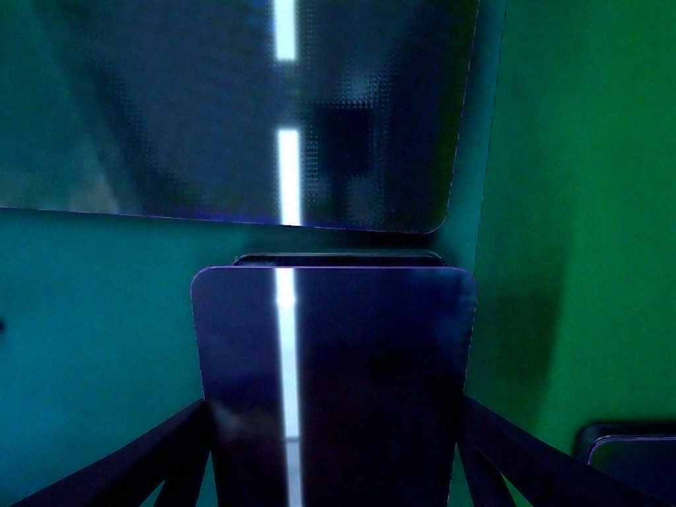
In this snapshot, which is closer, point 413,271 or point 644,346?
point 413,271

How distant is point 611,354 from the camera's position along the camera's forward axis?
0.459ft

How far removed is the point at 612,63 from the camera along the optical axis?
0.111m

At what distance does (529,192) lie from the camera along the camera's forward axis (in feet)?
0.400

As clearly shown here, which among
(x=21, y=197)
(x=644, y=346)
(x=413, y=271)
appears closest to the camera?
(x=413, y=271)

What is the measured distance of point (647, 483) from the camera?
0.478ft

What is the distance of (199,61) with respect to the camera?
0.101 meters

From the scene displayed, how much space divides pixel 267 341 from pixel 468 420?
61mm

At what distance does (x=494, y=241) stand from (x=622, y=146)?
0.051m

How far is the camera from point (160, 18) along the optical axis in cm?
9.8

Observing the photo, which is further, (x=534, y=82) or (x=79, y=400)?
(x=79, y=400)

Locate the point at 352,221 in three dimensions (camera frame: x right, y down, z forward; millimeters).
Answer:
(5, -10, 114)

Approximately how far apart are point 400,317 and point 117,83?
4.15 inches

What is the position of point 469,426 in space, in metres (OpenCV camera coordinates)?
(0.037, 0.048, 0.098)

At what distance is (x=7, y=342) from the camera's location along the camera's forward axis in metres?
0.137

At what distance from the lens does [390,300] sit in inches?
3.66

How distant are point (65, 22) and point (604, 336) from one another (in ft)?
0.687

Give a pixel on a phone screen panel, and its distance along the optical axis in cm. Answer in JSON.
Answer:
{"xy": [305, 383], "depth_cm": 10.1}
